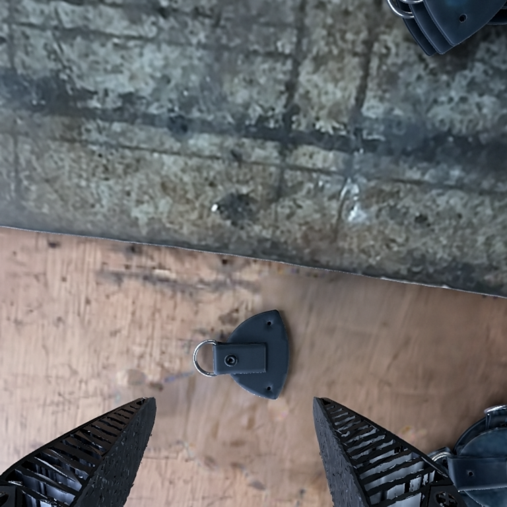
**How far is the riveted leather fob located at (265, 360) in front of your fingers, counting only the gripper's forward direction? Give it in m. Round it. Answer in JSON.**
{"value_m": 0.03}

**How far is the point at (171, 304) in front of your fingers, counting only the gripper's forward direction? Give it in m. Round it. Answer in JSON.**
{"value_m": 0.04}

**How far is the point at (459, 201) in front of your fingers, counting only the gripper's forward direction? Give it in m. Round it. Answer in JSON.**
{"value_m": 0.02}

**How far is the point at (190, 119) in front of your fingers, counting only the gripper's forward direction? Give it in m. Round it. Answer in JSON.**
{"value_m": 0.02}

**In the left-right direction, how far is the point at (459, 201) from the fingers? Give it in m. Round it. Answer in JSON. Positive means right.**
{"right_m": 0.10}

